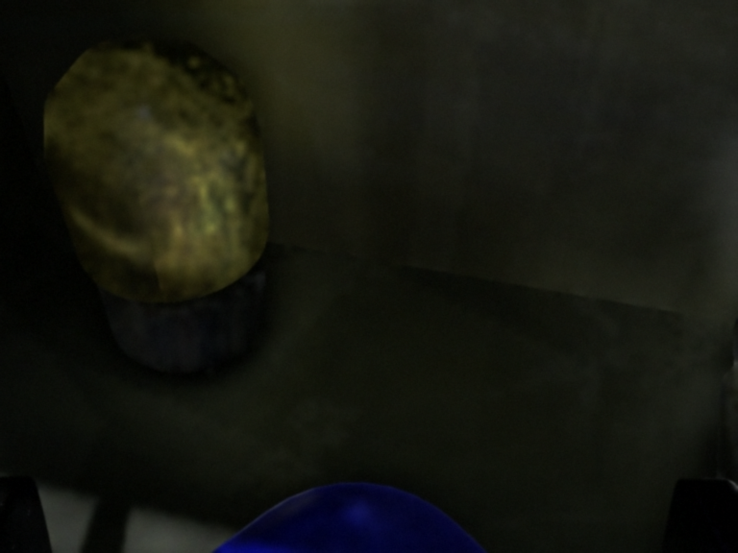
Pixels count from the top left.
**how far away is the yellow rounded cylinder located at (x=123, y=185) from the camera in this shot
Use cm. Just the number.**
13.1

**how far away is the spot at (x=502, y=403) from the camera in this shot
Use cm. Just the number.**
16.8

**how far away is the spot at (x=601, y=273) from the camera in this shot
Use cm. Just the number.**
18.7

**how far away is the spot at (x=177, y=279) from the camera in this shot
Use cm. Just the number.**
14.8

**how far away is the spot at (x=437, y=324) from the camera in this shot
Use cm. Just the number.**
18.6

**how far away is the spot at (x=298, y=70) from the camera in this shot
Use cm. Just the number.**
16.9

